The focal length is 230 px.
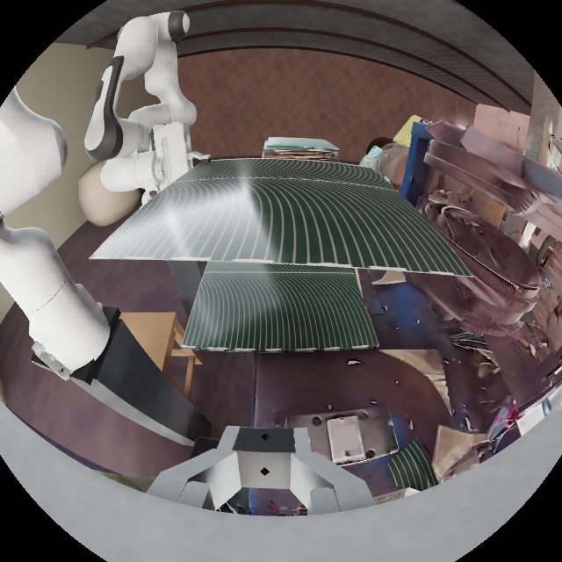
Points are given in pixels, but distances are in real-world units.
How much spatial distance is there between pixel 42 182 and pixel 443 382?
0.721 meters

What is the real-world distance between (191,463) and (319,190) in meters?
0.299

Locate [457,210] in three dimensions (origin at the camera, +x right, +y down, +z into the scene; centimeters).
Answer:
(43.3, -17.4, 42.4)

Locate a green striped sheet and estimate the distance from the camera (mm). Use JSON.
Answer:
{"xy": [199, 225], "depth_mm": 203}

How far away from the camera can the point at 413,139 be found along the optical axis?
484 mm

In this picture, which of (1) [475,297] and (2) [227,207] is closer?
(2) [227,207]

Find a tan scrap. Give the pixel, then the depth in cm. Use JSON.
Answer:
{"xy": [421, 361], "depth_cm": 36.3}

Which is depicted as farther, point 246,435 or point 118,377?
point 118,377

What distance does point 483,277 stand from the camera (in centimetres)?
24.3

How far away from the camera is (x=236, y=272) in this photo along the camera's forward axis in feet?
1.736

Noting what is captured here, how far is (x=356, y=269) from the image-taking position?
0.564 meters

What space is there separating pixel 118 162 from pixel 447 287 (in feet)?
2.339

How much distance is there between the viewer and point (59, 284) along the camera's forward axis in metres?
0.226

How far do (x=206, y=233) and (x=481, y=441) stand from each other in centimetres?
53.0

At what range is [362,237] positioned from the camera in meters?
0.192

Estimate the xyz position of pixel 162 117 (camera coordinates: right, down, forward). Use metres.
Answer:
(-0.371, -0.511, 0.512)

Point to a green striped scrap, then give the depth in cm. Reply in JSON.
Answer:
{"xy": [412, 472], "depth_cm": 21.2}

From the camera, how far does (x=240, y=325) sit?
41.7cm

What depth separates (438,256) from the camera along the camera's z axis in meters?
0.177

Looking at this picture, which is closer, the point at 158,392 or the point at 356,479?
the point at 356,479
